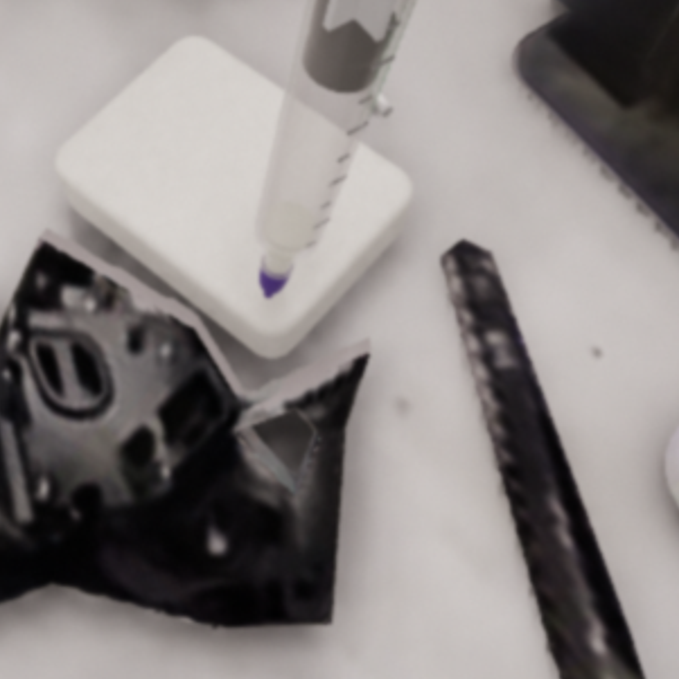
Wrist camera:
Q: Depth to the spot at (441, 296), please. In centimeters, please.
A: 16 centimeters
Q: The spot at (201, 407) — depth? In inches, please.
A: 5 inches
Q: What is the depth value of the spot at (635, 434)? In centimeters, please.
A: 15 centimeters
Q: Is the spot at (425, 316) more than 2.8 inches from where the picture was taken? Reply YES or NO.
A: YES
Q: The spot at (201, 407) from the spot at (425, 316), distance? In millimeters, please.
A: 57 millimeters
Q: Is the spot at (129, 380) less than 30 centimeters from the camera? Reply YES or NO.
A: YES
